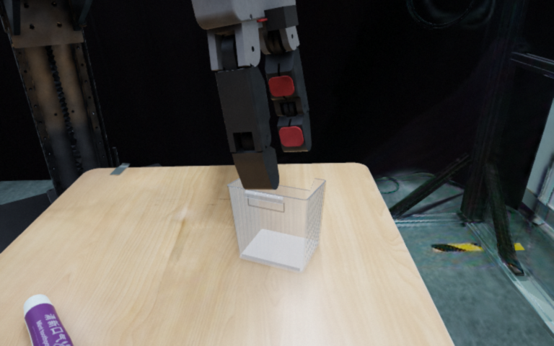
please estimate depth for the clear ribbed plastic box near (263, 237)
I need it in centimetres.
51.6 centimeters from the camera.

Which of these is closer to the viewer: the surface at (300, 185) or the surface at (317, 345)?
It looks like the surface at (317, 345) is nearer.

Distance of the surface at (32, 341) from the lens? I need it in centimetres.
Close to 40.6 centimeters.

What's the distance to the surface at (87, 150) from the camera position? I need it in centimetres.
Depth: 106.2 centimeters.

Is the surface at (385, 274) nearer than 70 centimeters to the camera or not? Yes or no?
Yes

